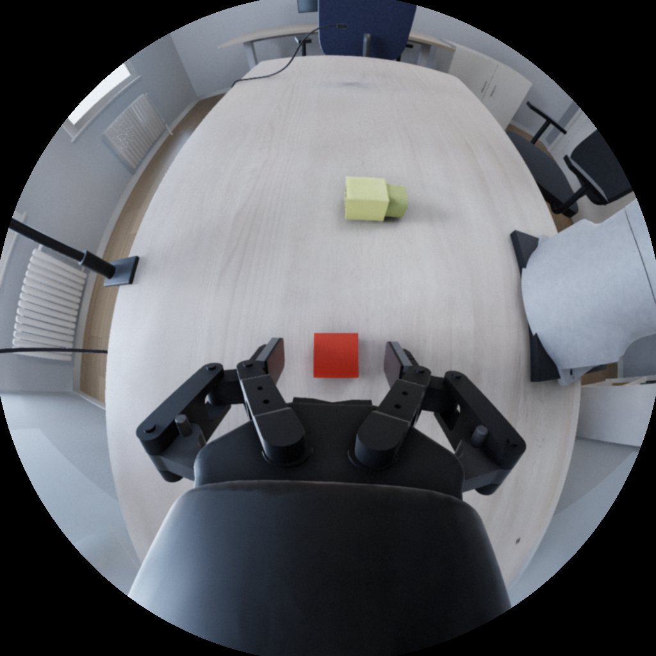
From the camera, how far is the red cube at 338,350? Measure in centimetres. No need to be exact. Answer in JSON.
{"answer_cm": 15}
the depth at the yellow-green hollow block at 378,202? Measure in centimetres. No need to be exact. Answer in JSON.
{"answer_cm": 18}
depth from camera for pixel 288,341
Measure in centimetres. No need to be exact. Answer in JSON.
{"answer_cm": 18}
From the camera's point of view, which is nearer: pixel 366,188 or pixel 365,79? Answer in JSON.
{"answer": "pixel 366,188"}
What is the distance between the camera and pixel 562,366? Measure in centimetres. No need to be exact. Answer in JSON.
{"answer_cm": 15}
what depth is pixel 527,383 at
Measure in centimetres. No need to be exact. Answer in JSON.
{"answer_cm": 17}
